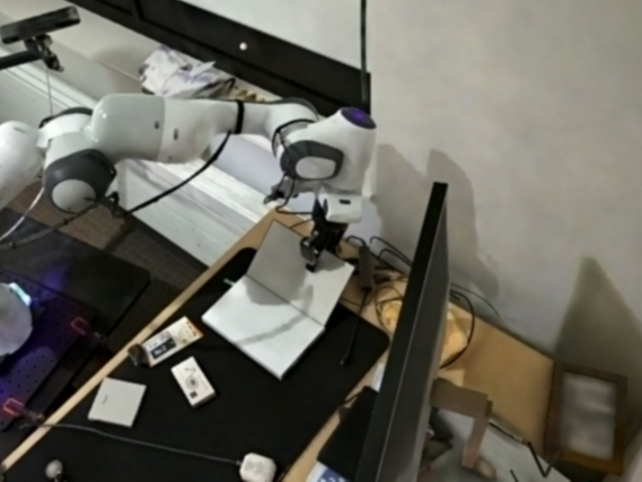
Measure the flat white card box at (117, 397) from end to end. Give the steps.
True size ≈ 8.4 cm
Edge pixels: (112, 423), (121, 381)
Size in the image = sqrt((121 - 112)^2 + (423 - 381)^2) = 43 px
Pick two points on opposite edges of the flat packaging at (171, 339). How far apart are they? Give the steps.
True size ≈ 14.6 cm
Edge pixels: (132, 361), (194, 327)
Size in the image = sqrt((194 - 132)^2 + (361 - 327)^2) = 71 px
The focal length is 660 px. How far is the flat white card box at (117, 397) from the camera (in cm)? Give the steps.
Depth = focal length * true size / size in the image = 660 * 8.4 / 43 = 128.9 cm
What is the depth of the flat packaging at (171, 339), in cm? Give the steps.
Depth = focal length * true size / size in the image = 660 * 14.6 / 71 = 135.7 cm
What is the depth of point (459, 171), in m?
1.311
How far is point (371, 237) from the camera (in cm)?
165.7
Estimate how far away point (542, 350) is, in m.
1.497
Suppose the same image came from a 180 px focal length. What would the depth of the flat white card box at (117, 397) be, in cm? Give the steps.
Depth = focal length * true size / size in the image = 180 * 8.4 / 43 = 35.2 cm
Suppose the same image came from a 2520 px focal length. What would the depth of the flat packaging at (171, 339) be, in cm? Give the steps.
Depth = focal length * true size / size in the image = 2520 * 14.6 / 71 = 518.2 cm
